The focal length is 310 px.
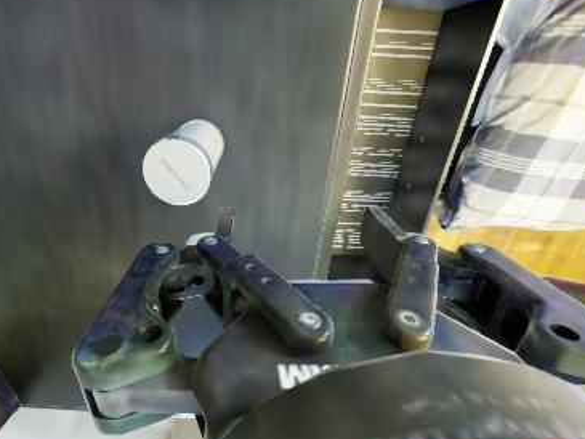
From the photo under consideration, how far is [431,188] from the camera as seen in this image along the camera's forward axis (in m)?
0.61

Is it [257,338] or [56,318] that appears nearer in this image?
[257,338]

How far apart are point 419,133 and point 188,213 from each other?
53.3 cm

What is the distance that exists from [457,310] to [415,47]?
2.098 feet

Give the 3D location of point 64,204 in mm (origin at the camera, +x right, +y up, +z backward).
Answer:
(-233, 15, -285)

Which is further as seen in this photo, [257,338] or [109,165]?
[109,165]

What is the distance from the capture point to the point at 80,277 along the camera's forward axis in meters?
0.32

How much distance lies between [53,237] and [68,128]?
0.407ft

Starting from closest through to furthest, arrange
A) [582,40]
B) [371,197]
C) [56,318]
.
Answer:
1. [56,318]
2. [371,197]
3. [582,40]

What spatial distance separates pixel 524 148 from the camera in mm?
929

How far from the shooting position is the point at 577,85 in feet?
2.83

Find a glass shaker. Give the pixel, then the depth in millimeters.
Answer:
[199, 130], 224 millimeters

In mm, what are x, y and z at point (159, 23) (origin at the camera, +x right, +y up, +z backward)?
(-104, 152, -233)

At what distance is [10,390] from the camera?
391mm

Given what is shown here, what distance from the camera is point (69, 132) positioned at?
0.843 feet

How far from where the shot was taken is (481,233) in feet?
5.86

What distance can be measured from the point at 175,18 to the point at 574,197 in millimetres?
1173

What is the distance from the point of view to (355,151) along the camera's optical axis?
71.2cm
